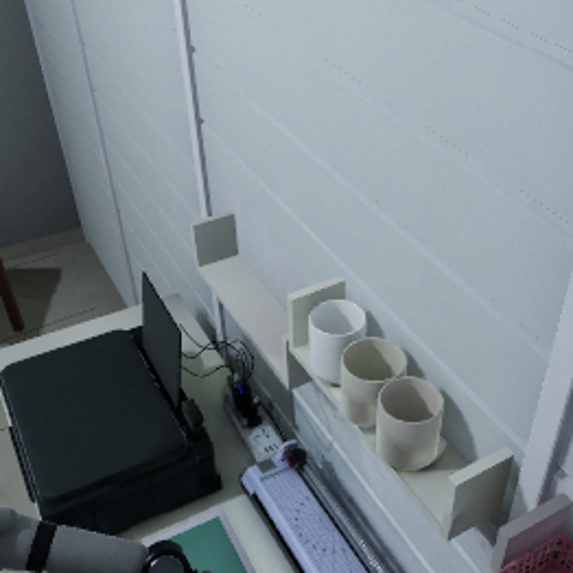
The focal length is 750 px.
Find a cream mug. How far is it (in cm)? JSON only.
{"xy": [396, 436], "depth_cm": 95.8}
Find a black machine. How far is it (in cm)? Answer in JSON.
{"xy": [75, 418], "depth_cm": 143.6}
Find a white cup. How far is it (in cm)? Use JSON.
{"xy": [337, 326], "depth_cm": 115.7}
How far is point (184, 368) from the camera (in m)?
1.758
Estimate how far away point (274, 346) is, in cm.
136.4
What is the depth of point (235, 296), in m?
1.475
